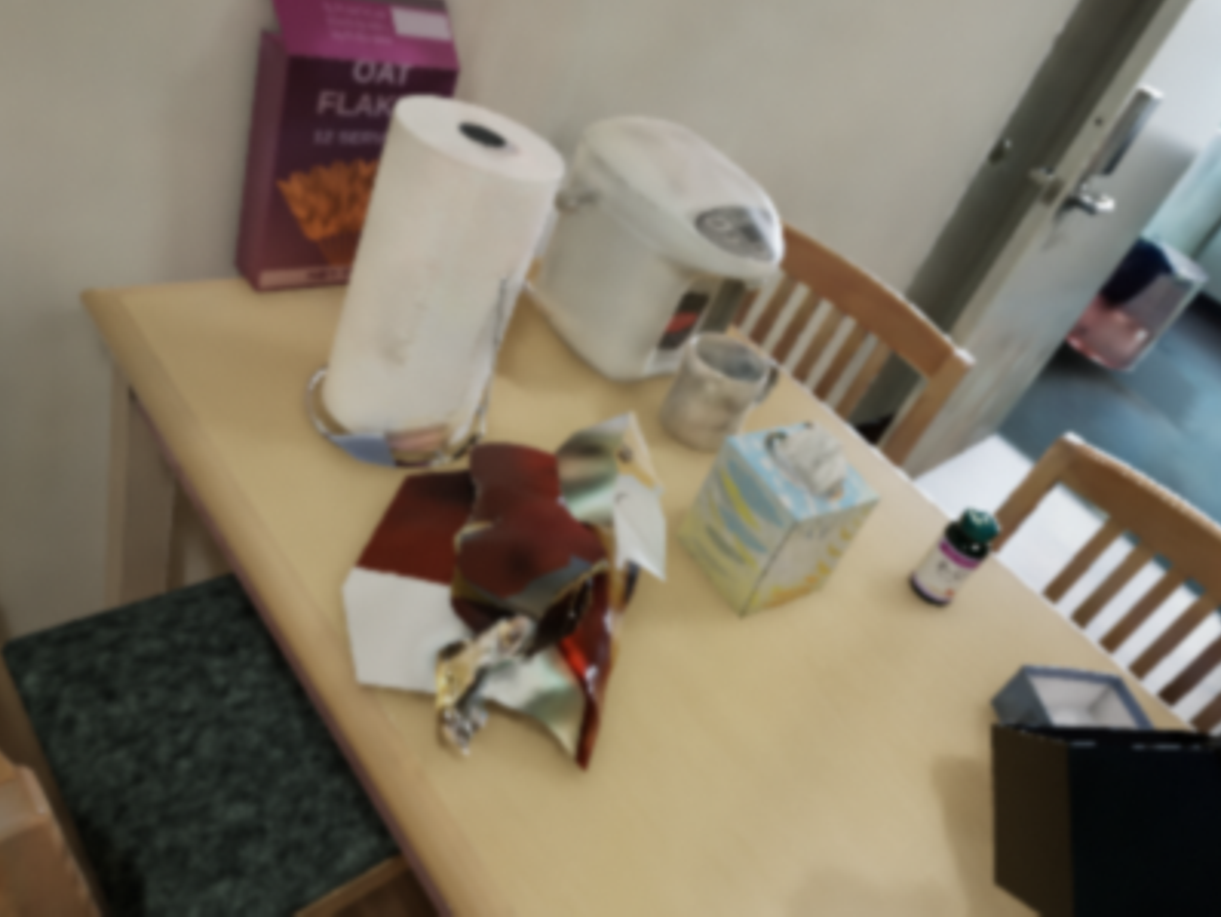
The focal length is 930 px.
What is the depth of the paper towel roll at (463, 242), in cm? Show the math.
Real size ≈ 30.8 cm
Opposite edges: (410, 450), (497, 113)
Size in the image = √((497 − 410)² + (450 − 113)²) = 348 px
Distance = focal length × real size ÷ size in the image = 930 × 30.8 ÷ 348 = 82.3 cm
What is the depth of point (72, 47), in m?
0.770
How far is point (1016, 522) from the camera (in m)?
1.243
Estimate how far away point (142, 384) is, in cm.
82.0
